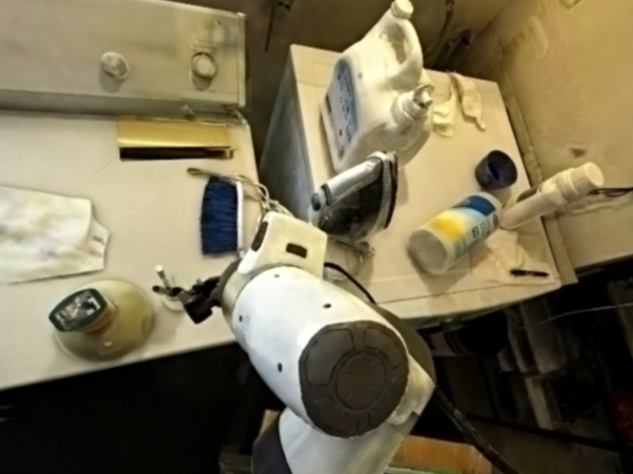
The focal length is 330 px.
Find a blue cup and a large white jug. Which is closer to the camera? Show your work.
Blue cup: pixel (509, 179), depth: about 90.4 cm
Large white jug: pixel (378, 103), depth: about 58.3 cm
Compare the depths: 58.3 < 90.4
Answer: large white jug
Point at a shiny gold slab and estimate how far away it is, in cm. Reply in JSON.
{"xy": [197, 130], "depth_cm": 71.9}
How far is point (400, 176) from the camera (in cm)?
80.4
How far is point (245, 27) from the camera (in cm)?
66.2
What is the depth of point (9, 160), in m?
0.584
